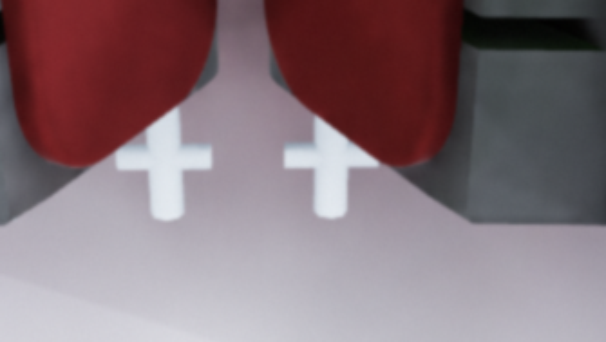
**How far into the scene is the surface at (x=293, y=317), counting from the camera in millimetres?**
220mm

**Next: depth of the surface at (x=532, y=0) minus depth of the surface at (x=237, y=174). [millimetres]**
-121mm

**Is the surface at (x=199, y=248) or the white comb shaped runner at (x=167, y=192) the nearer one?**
the white comb shaped runner at (x=167, y=192)

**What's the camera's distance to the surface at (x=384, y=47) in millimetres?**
106mm

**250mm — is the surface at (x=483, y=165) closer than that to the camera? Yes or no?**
yes

